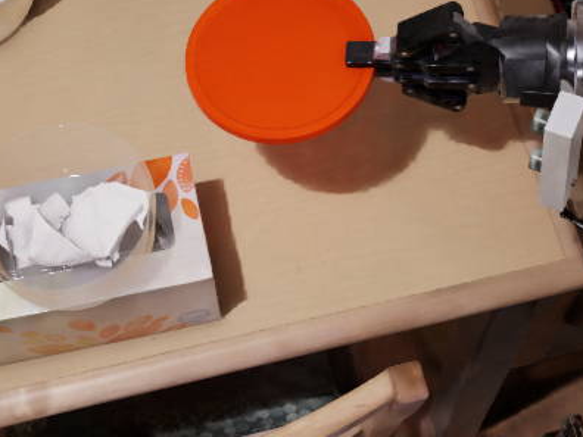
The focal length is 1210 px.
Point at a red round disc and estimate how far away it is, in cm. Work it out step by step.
Location: (252, 77)
Opposite edges: (185, 59), (344, 59)
Size in pixels = 344 - 185 = 159 px
Real size ≈ 13.1 cm
Distance = focal length · real size / size in pixels = 1210 · 13.1 / 159 = 99.7 cm
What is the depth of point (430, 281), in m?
1.15
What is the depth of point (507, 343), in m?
1.39
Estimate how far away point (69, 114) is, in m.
1.22
